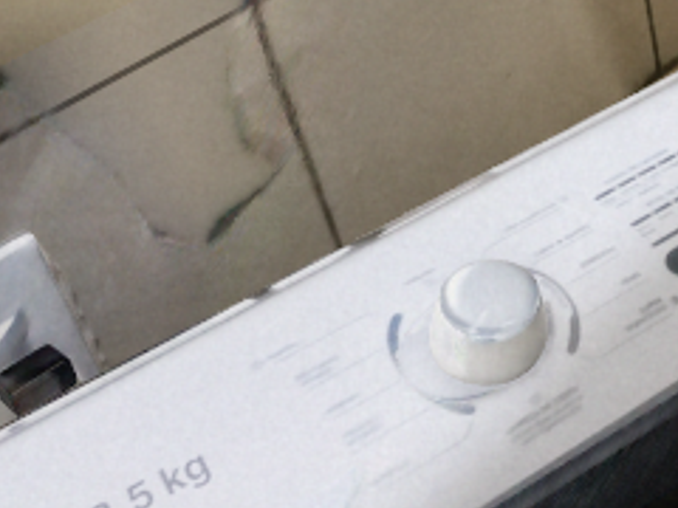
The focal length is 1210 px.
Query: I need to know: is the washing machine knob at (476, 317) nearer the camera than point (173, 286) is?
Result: yes
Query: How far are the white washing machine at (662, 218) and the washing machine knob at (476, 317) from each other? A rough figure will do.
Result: It's about 13 cm.
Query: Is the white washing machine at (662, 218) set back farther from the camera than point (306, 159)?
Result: no
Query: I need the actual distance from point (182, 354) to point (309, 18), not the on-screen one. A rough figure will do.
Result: Roughly 21 cm.
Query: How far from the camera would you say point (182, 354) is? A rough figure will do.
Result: Point (182, 354) sits about 63 cm away.
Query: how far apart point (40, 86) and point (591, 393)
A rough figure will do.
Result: Around 31 cm, point to point.
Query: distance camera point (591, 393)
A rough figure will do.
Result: That's 57 cm.
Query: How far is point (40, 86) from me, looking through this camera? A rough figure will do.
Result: 62 cm, roughly.
